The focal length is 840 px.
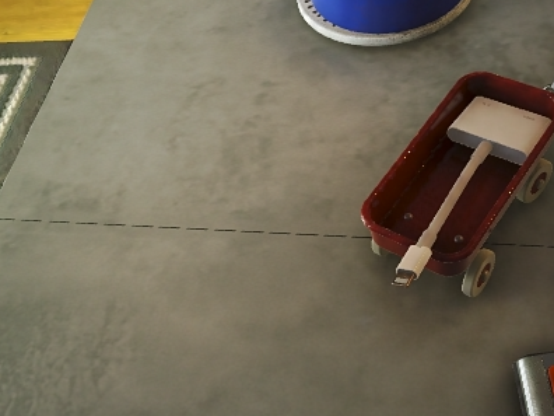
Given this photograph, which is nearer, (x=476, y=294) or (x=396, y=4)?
(x=476, y=294)

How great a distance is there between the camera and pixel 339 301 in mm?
367

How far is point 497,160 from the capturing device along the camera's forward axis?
0.37 metres

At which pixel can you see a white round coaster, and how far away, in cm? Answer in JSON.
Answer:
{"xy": [318, 24], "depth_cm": 47.4}

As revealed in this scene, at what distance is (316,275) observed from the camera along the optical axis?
0.38 m

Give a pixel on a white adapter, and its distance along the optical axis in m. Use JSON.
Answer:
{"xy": [486, 135], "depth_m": 0.361}

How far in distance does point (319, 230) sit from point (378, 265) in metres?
0.03

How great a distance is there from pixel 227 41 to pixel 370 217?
0.636 ft

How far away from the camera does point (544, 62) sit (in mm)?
434

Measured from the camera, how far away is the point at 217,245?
39.8 cm

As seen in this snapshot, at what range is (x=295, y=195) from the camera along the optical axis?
1.341 ft

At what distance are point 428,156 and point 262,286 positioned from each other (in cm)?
9.5

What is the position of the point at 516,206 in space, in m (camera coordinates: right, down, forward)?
(0.109, -0.001, 0.382)

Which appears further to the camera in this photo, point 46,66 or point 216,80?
point 46,66

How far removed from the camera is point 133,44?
50.4cm

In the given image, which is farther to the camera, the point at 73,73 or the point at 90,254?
the point at 73,73

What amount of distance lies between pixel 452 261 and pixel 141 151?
7.64 inches

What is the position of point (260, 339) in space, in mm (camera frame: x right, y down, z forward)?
(-7, 57, 363)

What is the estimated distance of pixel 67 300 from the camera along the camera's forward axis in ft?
1.29
